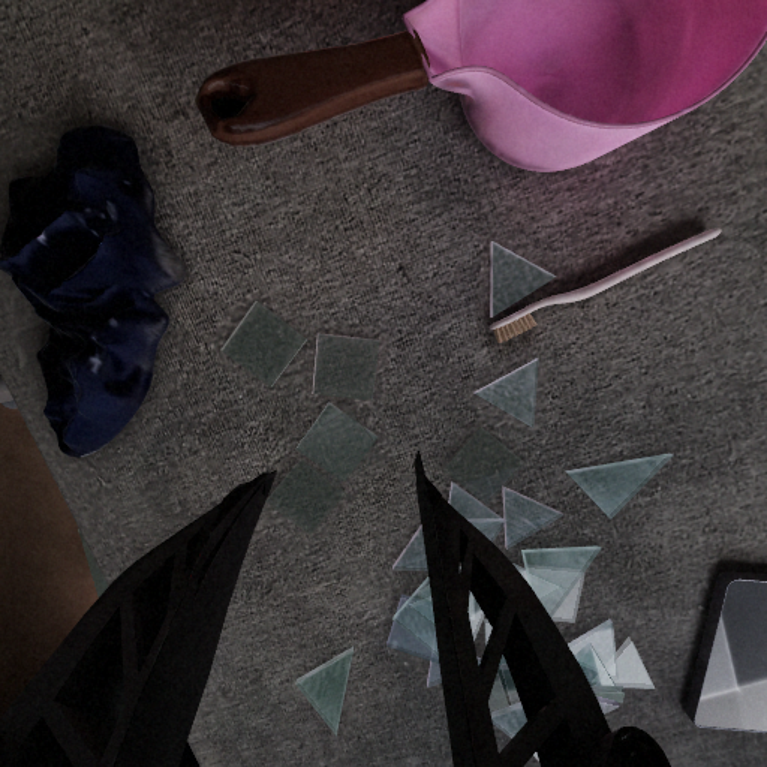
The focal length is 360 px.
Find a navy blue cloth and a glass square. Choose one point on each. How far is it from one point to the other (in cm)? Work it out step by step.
Navy blue cloth: at (101, 255), depth ≈ 25.3 cm
Glass square: at (258, 340), depth ≈ 29.3 cm
Difference in the image plane ≈ 11.1 cm
Depth difference = 29.3 - 25.3 = 4.0 cm
Straight-line distance = √(difference in the image plane² + depth difference²) = √(11.1² + 4.0²) = 11.8 cm
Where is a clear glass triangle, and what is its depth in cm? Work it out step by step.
Position in the image: (330, 677)
Edges: (296, 681), (345, 691)
Size in pixels = √((345 - 296)² + (691 - 681)²) = 50 px
True size ≈ 4.8 cm
Distance = focal length × true size / size in pixels = 360 × 4.8 / 50 = 34.6 cm
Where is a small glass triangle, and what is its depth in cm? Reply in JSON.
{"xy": [608, 656], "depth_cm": 32.8}
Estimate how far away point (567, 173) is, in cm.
27.4
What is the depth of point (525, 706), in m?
0.076
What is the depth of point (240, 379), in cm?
30.3
